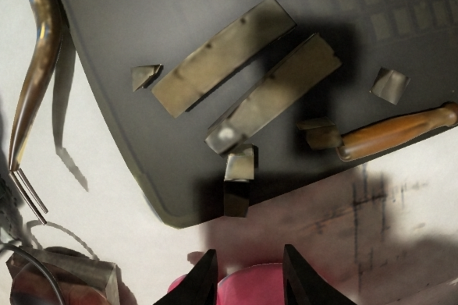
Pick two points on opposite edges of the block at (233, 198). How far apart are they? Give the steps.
Physical size ≈ 1.4 cm
Endpoints: (223, 198), (249, 198)
Size in the image = 249 − 223 = 26 px
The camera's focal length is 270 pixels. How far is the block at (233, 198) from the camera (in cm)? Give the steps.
Depth = focal length × physical size ÷ size in the image = 270 × 1.4 ÷ 26 = 14.5 cm
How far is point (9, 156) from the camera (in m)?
0.095
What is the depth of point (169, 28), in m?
0.111
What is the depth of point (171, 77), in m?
0.106
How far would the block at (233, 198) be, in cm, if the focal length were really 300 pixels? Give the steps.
Depth = focal length × physical size ÷ size in the image = 300 × 1.4 ÷ 26 = 16.2 cm
